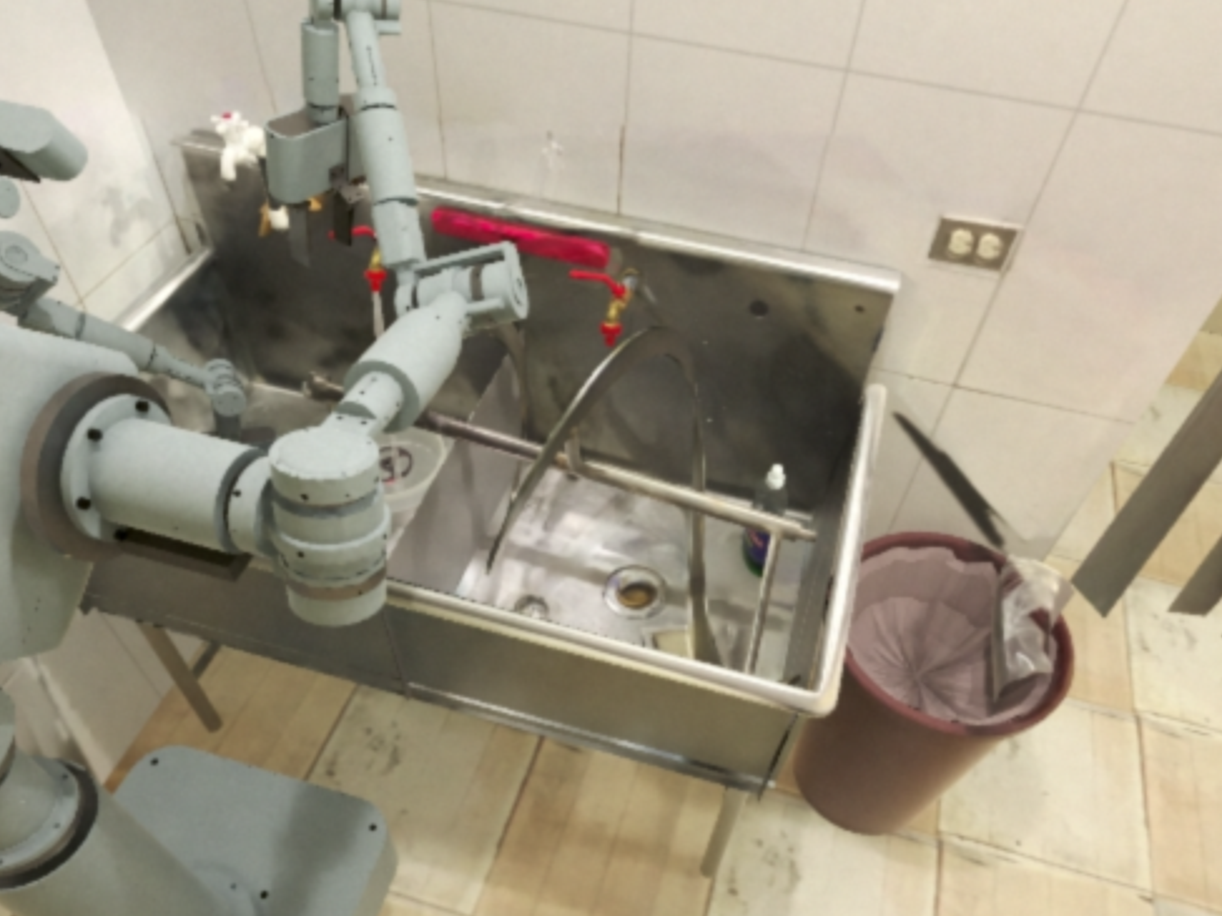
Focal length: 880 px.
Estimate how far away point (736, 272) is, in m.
1.418
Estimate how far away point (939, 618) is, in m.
1.780
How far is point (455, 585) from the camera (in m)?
1.613
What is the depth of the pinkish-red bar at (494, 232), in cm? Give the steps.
Physical size: about 31.1 cm
Edge pixels: (432, 218), (609, 258)
Apparent size = sqrt((609 - 432)^2 + (258 - 218)^2) = 181 px
Depth = focal length * physical size / apparent size = 880 * 31.1 / 181 = 151.2 cm
